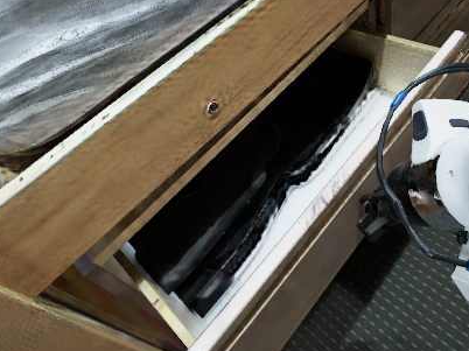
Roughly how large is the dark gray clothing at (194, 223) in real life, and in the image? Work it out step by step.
True size ~ 29.8 cm
Edges: (149, 276), (278, 127)
Apparent size = sqrt((278 - 149)**2 + (276 - 127)**2) = 197 px
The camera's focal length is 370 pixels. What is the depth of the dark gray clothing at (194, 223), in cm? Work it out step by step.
Distance from the camera = focal length * true size / apparent size = 370 * 29.8 / 197 = 56.0 cm
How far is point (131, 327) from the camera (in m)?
0.55
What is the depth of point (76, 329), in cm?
40.6
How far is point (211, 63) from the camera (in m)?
0.40
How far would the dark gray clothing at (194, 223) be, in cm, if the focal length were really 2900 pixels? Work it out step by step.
Distance from the camera = focal length * true size / apparent size = 2900 * 29.8 / 197 = 438.7 cm
